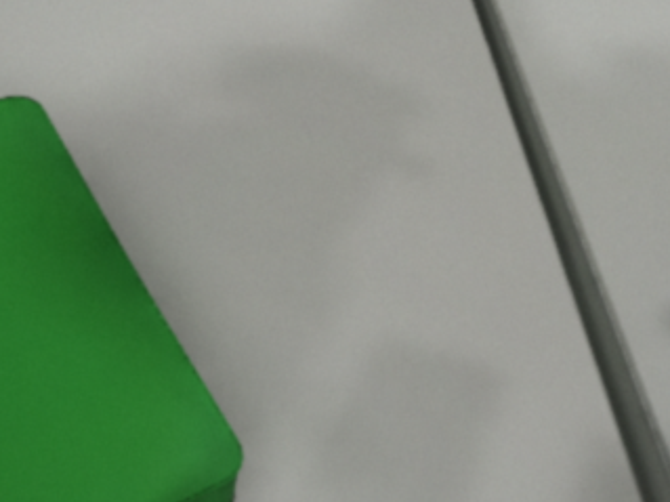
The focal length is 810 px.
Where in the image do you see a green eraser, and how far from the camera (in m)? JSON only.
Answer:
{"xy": [26, 339], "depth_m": 0.147}

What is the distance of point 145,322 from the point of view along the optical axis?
0.505 feet

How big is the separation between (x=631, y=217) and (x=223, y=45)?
0.403 feet

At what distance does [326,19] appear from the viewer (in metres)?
0.255

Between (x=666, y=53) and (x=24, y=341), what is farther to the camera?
(x=666, y=53)

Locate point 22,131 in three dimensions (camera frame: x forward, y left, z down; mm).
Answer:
(179, 67, -25)

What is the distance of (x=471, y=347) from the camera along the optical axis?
188mm

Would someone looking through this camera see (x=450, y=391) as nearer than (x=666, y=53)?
Yes

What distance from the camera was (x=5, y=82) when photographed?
8.53 inches

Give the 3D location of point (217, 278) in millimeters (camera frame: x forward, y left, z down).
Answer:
(189, 27, 7)

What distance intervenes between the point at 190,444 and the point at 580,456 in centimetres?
8.8

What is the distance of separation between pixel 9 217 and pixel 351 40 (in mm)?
125

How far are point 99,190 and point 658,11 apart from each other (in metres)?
0.196

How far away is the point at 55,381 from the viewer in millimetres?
143

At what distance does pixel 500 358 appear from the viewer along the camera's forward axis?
188mm

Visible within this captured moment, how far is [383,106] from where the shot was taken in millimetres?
235

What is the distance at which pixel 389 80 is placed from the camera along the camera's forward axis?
0.796ft
